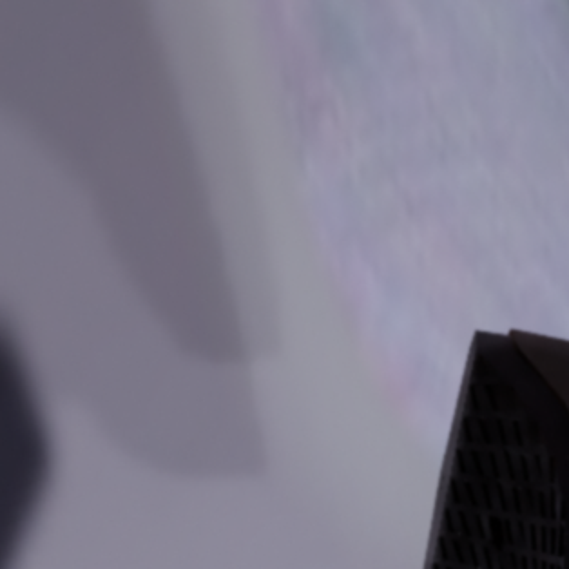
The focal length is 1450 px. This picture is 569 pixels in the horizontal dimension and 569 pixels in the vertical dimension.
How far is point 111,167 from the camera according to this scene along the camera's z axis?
0.172m

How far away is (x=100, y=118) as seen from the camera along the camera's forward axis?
17.2 cm

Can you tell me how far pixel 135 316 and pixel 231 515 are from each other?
2.6cm

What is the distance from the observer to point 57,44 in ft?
0.567

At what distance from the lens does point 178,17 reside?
17.3 cm

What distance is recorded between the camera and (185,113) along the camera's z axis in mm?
172

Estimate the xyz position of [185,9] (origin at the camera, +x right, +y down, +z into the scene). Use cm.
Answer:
(-1.2, -3.2, 17.3)

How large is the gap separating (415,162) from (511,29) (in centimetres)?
2.1

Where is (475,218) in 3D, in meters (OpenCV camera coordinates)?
(0.023, -0.008, 0.175)

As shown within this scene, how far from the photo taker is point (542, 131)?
18.0 cm

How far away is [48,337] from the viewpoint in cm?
17.1

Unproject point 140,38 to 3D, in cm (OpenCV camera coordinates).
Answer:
(-1.7, -2.9, 17.3)

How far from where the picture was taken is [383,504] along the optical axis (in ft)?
0.564

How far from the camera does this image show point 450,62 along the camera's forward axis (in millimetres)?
177
